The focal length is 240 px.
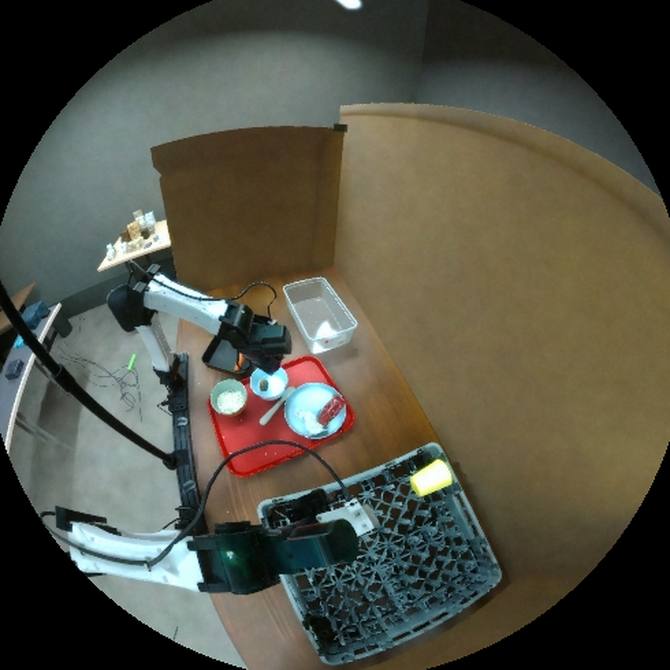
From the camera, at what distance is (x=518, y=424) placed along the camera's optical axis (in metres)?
0.385

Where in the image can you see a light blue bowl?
[275,383]

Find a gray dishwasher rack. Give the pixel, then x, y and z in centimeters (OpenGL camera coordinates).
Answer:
(465, 524), at (34.9, -51.3, -44.4)

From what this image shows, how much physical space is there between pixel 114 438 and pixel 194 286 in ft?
4.522

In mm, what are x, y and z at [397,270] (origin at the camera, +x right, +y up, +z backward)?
(195, 203, -723)

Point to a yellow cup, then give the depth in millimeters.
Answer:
(432, 473), 471 millimeters

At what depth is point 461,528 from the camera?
460 millimetres

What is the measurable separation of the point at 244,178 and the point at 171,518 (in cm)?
181.8

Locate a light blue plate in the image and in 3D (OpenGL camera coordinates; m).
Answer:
[309, 394], at (-0.081, -0.190, -0.754)

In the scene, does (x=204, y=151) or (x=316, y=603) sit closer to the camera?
(x=316, y=603)

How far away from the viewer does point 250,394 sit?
29.02 inches

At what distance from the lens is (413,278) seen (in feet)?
2.150

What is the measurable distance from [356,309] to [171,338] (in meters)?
1.699

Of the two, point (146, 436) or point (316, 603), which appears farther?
point (146, 436)

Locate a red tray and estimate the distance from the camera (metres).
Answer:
(230,427), 0.655 metres

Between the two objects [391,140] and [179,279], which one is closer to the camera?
[391,140]

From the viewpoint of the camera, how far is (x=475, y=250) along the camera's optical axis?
1.393 feet

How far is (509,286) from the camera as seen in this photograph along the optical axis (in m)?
0.368

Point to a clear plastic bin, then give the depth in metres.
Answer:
(305, 300), 1.052 metres

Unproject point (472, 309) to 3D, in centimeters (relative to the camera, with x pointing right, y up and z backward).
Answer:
(30.4, 5.5, -47.5)

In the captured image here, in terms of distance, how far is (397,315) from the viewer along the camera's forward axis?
0.788 meters

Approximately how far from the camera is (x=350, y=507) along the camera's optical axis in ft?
0.888

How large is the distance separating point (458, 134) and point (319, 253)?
2.968 ft
